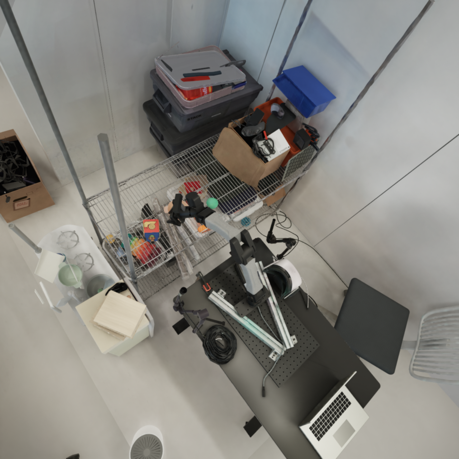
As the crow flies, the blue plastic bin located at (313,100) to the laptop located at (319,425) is 1.6m.
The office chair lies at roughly 2.1m from the camera.
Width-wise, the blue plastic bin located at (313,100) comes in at 0.2m.
